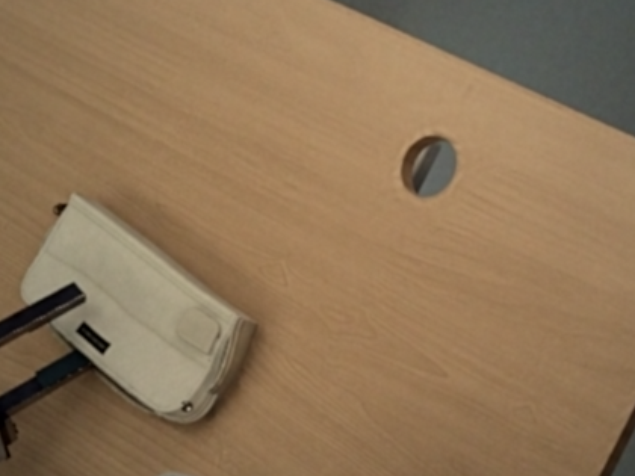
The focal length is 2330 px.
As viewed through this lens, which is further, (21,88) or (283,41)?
(21,88)

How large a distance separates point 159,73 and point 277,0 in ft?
0.41

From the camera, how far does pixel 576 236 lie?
66.83 inches

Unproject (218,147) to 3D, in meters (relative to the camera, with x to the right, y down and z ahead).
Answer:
(-0.081, -0.074, 1.902)

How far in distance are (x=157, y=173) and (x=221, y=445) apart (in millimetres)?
246

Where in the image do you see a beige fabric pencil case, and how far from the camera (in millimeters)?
(180, 351), 1829 millimeters

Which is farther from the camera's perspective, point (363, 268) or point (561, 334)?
point (363, 268)

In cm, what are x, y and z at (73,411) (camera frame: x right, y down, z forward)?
(-20.0, 14.2, 191.7)

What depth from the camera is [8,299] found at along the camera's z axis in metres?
1.99

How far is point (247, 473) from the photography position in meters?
1.81

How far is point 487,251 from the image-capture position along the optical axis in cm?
173.6

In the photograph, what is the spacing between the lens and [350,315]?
1.79 meters

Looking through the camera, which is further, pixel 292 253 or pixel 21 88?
pixel 21 88

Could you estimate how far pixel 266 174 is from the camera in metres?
1.87

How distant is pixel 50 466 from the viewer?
191.6 centimetres

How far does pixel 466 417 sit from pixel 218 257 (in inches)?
10.83

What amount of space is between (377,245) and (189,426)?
21.3 cm

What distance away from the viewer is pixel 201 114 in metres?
1.92
